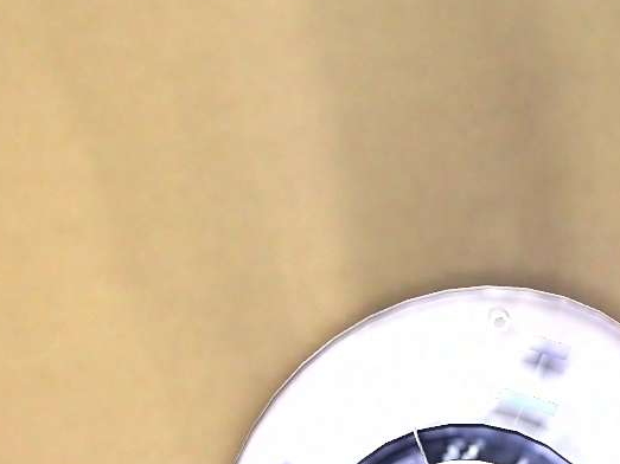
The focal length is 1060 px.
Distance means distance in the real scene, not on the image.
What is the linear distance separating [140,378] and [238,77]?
0.055 metres

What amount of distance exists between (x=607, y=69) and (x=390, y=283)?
1.90 inches

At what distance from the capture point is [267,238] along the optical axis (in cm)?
17.2

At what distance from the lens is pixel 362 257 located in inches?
6.77

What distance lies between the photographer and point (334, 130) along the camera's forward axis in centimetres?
16.5

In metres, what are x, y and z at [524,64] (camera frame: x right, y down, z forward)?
(0.033, -0.025, 0.159)

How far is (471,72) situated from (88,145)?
61mm

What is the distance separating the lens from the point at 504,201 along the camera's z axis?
16.7 cm

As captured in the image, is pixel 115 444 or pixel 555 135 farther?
pixel 115 444

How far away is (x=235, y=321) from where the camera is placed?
177 millimetres

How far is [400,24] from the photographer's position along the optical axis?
0.519 feet

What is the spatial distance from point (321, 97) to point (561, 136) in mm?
38

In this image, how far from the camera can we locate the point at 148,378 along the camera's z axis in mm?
182

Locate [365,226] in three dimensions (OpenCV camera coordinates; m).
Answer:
(0.009, -0.001, 0.170)

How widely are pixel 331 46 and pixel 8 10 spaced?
49mm

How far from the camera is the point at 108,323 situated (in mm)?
179

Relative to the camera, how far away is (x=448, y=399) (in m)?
0.176

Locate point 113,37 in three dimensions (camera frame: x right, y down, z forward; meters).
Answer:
(-0.030, -0.030, 0.162)
